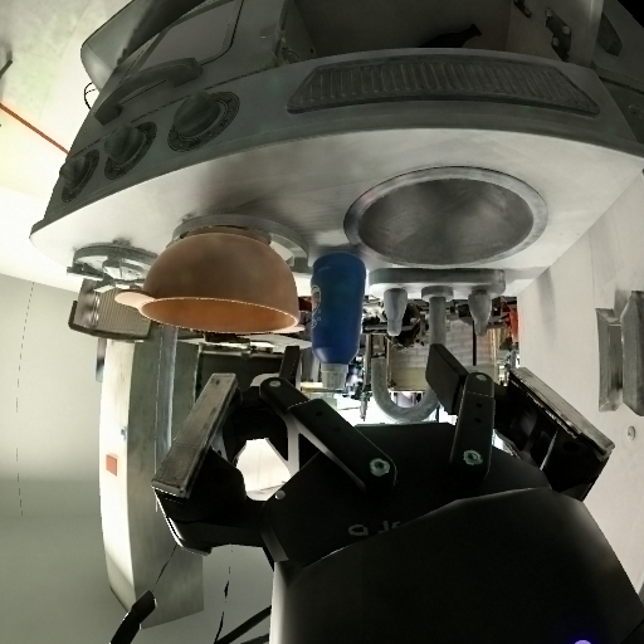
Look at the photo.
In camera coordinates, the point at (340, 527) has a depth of 6.0 cm.
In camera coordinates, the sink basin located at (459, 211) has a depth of 27.7 cm.
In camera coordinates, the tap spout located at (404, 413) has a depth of 33.8 cm.
